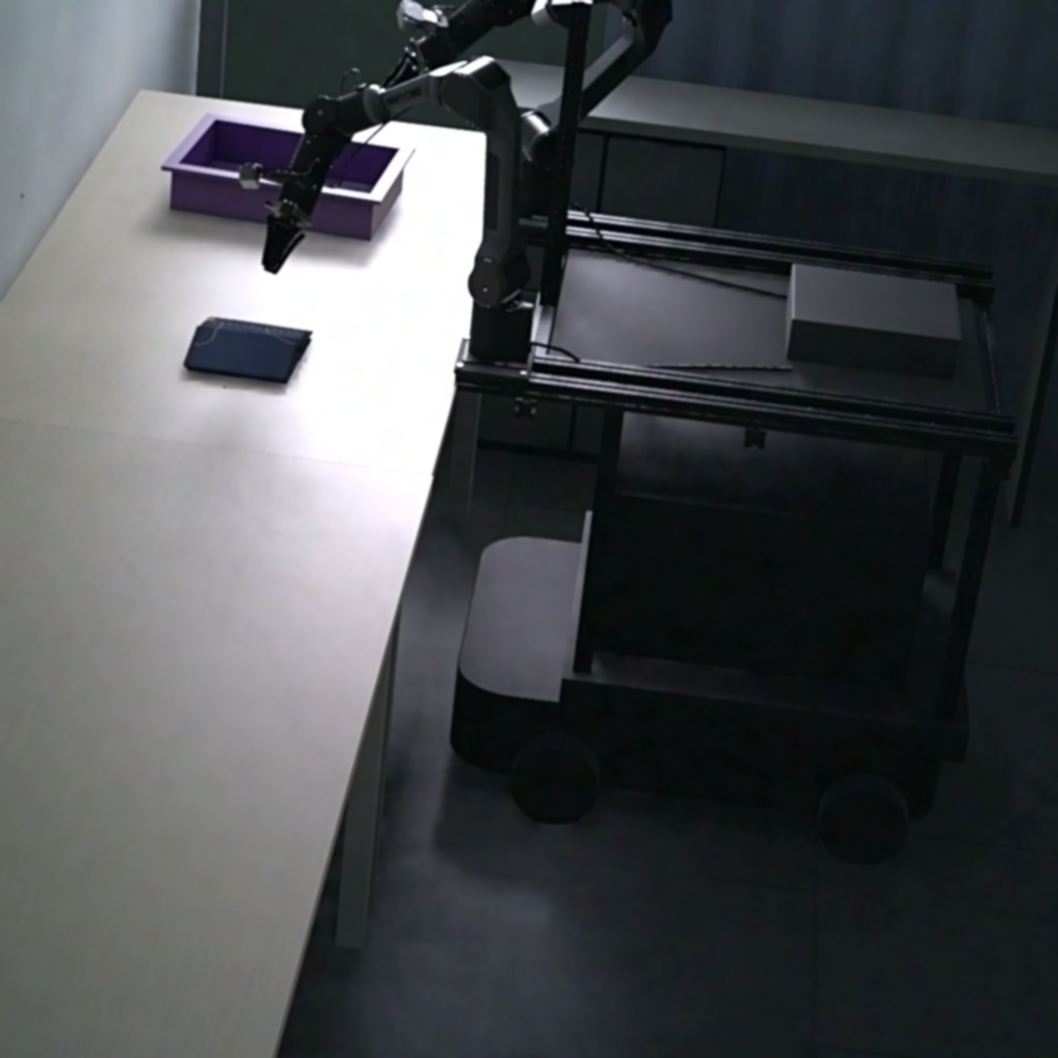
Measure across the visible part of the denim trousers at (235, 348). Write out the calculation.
Physical size ≈ 16.2 cm
Edges: (191, 342), (301, 358)
Size in the image = √((301 - 191)² + (358 - 342)²) = 111 px
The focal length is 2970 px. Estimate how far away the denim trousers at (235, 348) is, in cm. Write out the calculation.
Distance from the camera = focal length · physical size / size in the image = 2970 · 16.2 / 111 = 433.5 cm
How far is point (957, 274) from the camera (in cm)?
493.8
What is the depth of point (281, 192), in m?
4.338
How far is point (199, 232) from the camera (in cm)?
478.2
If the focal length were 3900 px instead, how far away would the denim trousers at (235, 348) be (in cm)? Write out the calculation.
Distance from the camera = focal length · physical size / size in the image = 3900 · 16.2 / 111 = 569.2 cm
